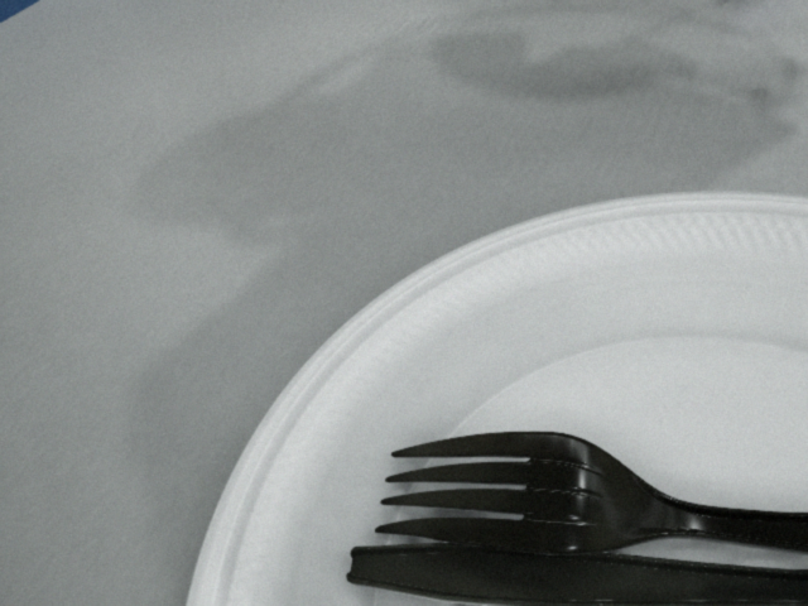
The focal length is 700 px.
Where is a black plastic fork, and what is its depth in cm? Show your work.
Pixel: (578, 506)
Opposite edges: (591, 443), (591, 554)
Size in the image = 554 − 443 = 111 px
Real size ≈ 2.4 cm
Depth = focal length × real size ÷ size in the image = 700 × 2.4 ÷ 111 = 15.1 cm
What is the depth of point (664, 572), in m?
0.142
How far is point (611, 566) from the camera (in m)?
0.146
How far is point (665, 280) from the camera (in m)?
0.201
